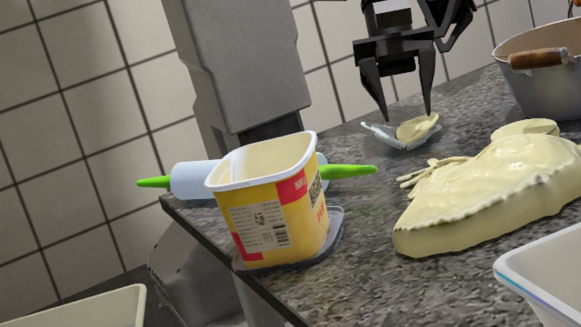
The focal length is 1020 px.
Is the metal pot located at (566,88) set back farther from the camera than the yellow margarine tub located at (283,216)? Answer yes or no.
Yes.

quick q: the clear plastic tub lid located at (335,212) under 40 centimetres from the cam? Answer yes or no.
No.

Would the white plastic pastry mold located at (383,135) be more than 300 centimetres from the camera in this shot? Answer yes or no.
No.

For this image, determine the depth of the yellow dough round located at (409,128). (in centimeters) No need to be exact. Spell it out.
One hundred twenty-six centimetres.

Tell me the distance from the viewpoint to pixel (398,145). (in centimeters) No need to be exact. Spell it out.
One hundred twenty-four centimetres.

